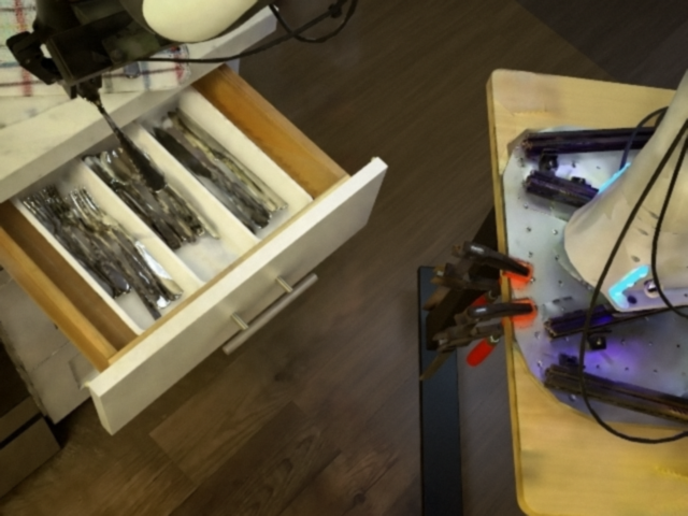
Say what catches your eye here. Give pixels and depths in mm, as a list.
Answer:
- cutlery (183, 210): 1063 mm
- knife (244, 205): 1081 mm

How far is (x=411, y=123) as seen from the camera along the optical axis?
7.096 ft

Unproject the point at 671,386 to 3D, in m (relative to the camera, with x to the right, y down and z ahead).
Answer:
(0.431, 0.169, 1.061)

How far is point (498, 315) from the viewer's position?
105.1cm

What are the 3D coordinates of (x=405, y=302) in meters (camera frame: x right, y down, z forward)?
(0.146, 0.106, 1.905)

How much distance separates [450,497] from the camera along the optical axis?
1.620m

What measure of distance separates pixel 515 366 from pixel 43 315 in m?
0.679

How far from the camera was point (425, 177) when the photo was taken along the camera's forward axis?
6.841 ft

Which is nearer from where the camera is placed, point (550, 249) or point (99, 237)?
point (99, 237)

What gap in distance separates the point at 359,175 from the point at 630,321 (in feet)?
1.393

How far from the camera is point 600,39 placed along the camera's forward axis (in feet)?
7.980

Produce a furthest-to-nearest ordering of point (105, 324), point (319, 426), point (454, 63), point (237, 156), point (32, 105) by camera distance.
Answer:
point (454, 63) → point (319, 426) → point (237, 156) → point (105, 324) → point (32, 105)

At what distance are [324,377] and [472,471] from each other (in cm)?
37.9

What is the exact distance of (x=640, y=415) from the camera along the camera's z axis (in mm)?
1034

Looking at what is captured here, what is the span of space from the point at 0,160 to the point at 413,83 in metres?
1.518

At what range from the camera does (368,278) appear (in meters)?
1.919

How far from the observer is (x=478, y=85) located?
2.265 metres

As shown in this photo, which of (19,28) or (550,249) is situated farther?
(550,249)
